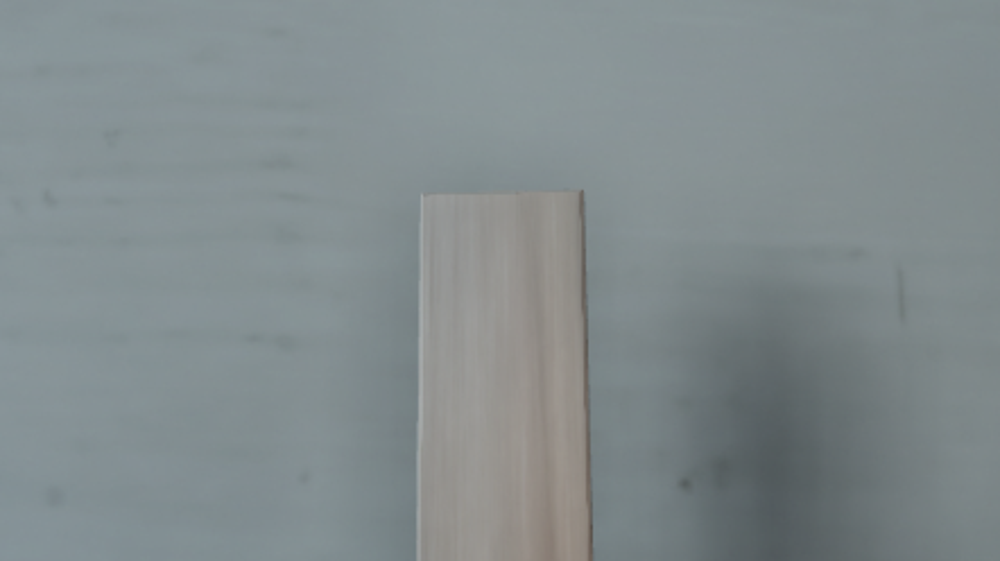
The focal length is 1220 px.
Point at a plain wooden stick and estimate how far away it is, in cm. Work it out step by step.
Pixel: (476, 451)
Edges: (416, 547), (592, 547)
Size in pixels = 592 − 416 = 176 px
Real size ≈ 1.7 cm
Depth = focal length × real size / size in pixels = 1220 × 1.7 / 176 = 11.8 cm
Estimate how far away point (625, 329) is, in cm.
17.5
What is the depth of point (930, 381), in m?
0.173
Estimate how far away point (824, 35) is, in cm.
18.6
